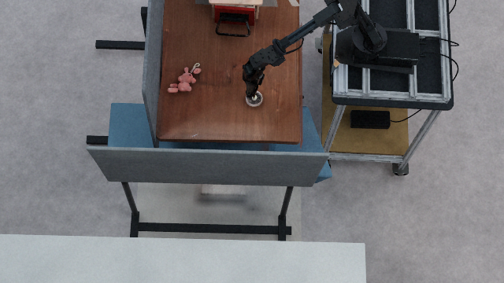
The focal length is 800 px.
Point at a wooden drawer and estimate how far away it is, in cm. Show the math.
Pixel: (246, 17)
Edge pixels: (215, 20), (254, 20)
Apparent span = 254 − 215 = 39 px
Actual span ≈ 11.8 cm
Depth = focal length × actual span / apparent span = 800 × 11.8 / 39 = 242.1 cm
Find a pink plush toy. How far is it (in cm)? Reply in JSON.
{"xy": [183, 82], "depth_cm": 230.5}
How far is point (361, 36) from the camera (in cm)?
226.4
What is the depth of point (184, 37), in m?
2.384
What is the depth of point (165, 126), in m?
2.280
